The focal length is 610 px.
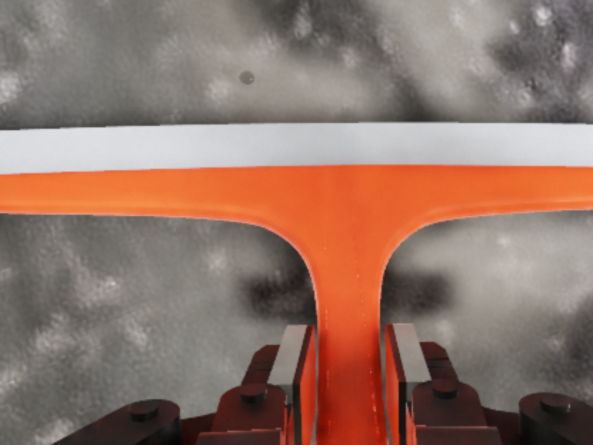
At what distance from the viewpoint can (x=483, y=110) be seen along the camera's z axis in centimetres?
20.3

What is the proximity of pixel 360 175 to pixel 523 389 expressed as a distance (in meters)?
0.096

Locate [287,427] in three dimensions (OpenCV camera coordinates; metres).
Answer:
(-0.001, 0.038, 0.114)

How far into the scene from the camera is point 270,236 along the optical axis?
21.1 cm

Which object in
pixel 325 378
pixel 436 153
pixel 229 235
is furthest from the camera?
pixel 229 235

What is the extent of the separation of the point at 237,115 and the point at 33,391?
11.8 centimetres

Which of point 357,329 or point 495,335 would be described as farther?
point 495,335

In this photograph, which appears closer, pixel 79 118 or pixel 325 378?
pixel 325 378

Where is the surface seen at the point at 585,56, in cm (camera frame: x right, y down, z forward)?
(9.9, -5.7, 20.0)

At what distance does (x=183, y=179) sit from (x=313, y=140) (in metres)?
0.042

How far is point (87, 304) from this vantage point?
21.7 cm

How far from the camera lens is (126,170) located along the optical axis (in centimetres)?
18.9

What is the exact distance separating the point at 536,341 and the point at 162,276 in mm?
131

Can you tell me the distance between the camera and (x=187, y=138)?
0.645 ft

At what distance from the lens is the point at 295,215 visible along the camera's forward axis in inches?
6.80

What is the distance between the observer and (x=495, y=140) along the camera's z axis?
0.623ft

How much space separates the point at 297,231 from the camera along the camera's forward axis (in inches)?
6.68
